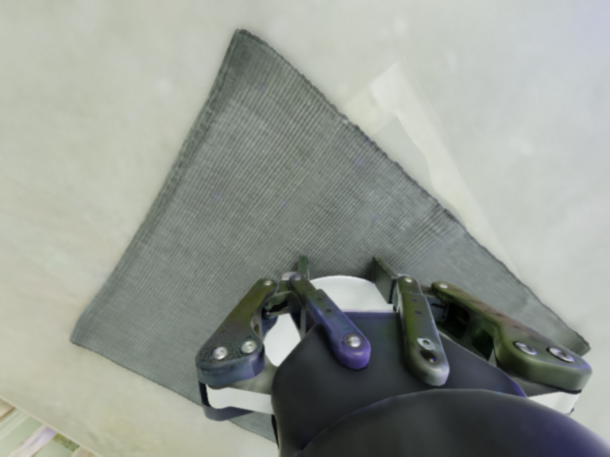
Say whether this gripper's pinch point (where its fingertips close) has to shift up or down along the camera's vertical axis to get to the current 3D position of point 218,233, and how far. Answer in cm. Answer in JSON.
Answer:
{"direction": "up", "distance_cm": 2.8}

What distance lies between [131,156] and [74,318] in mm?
182

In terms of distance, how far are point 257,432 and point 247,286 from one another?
20.8cm

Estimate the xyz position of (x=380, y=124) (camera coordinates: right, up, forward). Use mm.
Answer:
(58, 80, 139)

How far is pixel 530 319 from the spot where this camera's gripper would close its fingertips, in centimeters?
20.5

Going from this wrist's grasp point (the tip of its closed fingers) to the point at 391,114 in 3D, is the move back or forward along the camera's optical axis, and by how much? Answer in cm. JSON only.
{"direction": "back", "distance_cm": 3.1}

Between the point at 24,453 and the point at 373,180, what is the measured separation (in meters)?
0.561

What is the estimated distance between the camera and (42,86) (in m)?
0.132

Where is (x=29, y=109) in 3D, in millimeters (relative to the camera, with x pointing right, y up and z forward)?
(-205, 89, 136)

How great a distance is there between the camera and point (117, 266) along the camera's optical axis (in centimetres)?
16.7

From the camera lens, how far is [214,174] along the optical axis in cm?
14.5

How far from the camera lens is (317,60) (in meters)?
0.128

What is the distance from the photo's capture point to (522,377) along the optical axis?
0.068 meters

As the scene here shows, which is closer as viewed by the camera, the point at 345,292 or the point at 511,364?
the point at 511,364

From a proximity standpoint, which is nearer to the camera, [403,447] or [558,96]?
[403,447]

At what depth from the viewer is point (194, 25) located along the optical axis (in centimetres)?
12.3

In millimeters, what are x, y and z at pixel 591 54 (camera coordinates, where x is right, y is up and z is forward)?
(200, 122, 128)

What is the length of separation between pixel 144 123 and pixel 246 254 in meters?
0.127

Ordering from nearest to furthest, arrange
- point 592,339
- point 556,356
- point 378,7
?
point 556,356, point 378,7, point 592,339

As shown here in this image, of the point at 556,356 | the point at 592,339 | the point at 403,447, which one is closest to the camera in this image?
the point at 403,447

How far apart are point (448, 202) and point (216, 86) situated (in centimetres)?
20.2

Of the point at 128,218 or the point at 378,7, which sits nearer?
the point at 378,7

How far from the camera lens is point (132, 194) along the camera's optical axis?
6.01 inches

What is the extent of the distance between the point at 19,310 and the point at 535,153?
1.613 ft

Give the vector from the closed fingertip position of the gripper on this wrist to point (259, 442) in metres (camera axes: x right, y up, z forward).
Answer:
(-0.090, -0.246, 0.069)

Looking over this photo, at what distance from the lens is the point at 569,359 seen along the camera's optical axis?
0.064m

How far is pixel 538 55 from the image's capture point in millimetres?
128
